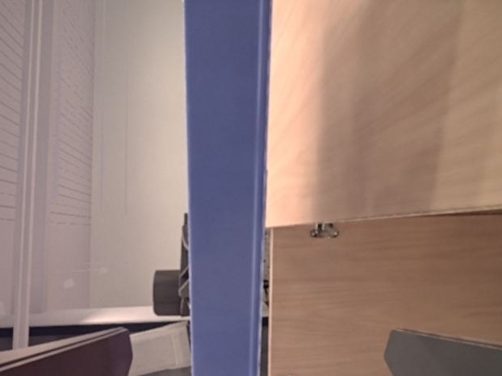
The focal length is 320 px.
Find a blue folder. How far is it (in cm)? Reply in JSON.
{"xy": [218, 221], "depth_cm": 14.9}
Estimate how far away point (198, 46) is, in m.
0.13
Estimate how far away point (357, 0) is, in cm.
24.6
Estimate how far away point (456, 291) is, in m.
0.73
